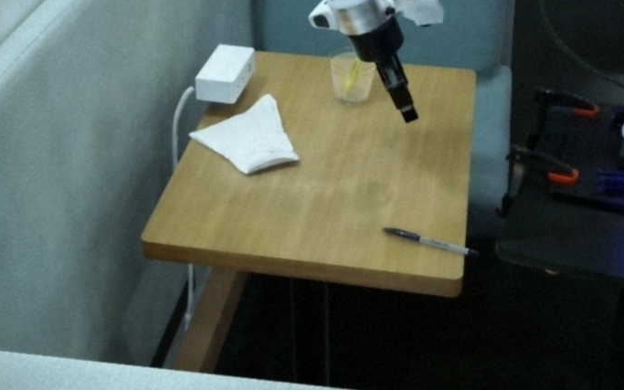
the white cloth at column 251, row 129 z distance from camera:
1.72 m
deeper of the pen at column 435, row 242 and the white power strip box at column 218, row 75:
The white power strip box
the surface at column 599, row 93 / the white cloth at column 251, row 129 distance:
0.62 m
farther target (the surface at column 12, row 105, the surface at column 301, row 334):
The surface at column 301, row 334
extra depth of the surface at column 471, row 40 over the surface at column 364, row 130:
0.65 m
